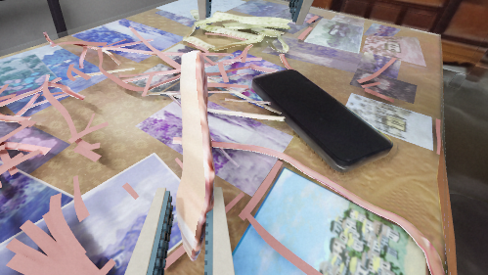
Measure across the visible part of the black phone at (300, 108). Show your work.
True size ~ 18.0 cm
Opposite edges: (255, 76), (372, 161)
Apparent size = sqrt((372 - 255)**2 + (161 - 76)**2) = 145 px
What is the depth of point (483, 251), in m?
0.565
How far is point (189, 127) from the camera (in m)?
0.145
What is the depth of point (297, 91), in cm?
36.5
